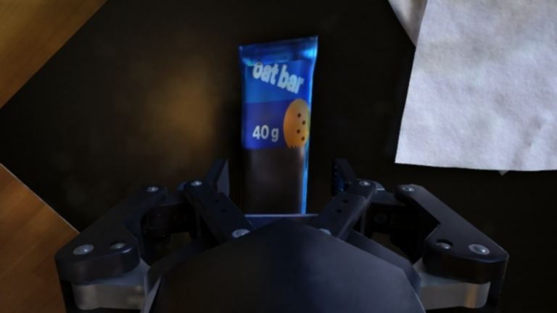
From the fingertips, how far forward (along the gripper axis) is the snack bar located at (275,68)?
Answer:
~0.9 centimeters
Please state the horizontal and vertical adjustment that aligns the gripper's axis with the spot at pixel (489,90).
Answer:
right by 12.6 centimeters, up by 4.7 centimeters
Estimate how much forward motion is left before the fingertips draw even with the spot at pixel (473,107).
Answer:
~1.6 centimeters
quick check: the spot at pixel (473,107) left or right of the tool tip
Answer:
right
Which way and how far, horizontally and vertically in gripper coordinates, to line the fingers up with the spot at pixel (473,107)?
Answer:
right by 11.9 centimeters, up by 3.7 centimeters
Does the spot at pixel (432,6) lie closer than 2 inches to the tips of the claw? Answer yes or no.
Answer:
no
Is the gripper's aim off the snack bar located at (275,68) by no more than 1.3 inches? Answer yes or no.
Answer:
no
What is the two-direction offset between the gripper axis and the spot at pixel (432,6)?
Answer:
right by 8.5 centimeters, up by 9.4 centimeters
